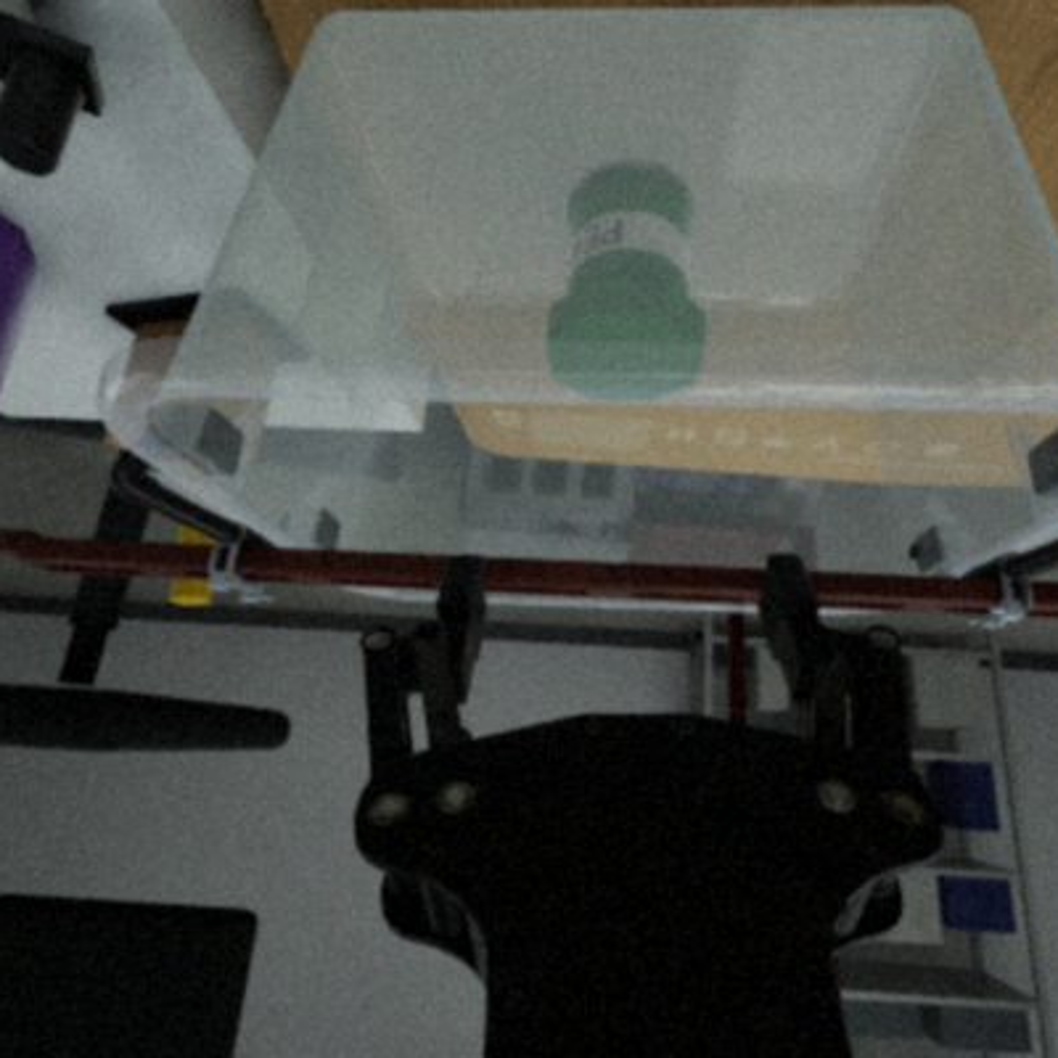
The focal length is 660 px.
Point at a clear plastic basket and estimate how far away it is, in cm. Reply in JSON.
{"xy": [392, 276], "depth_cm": 16.1}
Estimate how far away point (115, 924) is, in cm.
93.8
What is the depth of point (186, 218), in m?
0.275
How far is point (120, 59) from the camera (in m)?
0.211
